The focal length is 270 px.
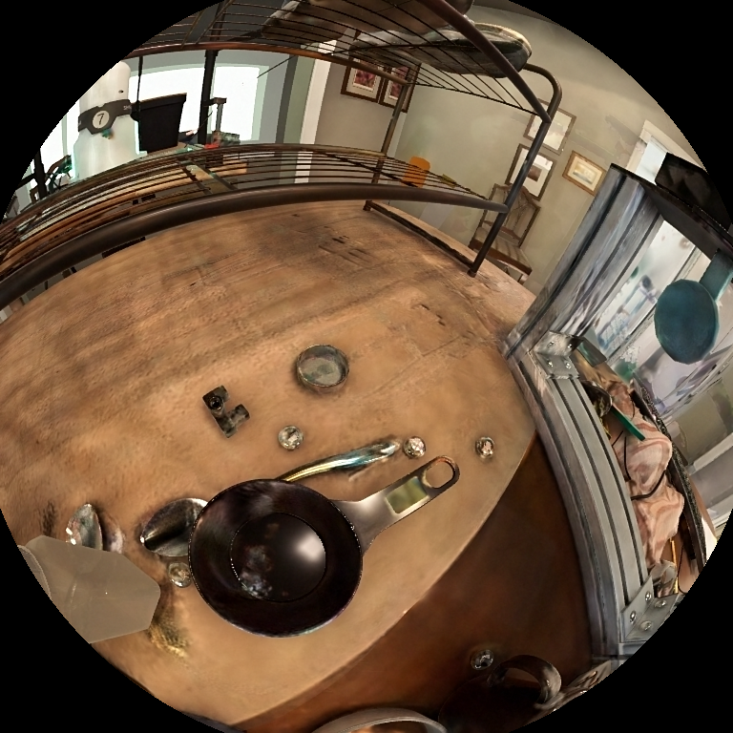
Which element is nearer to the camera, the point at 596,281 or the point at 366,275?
the point at 596,281

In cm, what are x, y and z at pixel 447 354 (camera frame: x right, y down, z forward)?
(8.8, -1.3, 28.7)

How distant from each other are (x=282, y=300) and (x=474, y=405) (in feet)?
0.76

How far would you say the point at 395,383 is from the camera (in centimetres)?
24.6

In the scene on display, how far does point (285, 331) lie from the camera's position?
0.838 feet

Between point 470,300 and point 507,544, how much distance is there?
0.33m

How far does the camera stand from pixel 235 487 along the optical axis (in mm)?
124

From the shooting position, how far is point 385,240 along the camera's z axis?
17.61 inches

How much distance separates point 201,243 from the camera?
0.33m

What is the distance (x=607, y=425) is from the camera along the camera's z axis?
0.949 feet

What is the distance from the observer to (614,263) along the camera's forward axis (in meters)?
0.17

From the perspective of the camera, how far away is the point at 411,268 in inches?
15.63

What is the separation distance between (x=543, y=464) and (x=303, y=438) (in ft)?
0.78

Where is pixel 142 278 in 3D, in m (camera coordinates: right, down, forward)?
(-0.297, -0.117, 0.260)

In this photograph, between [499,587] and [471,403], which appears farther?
[471,403]

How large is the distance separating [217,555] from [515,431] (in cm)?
27.2
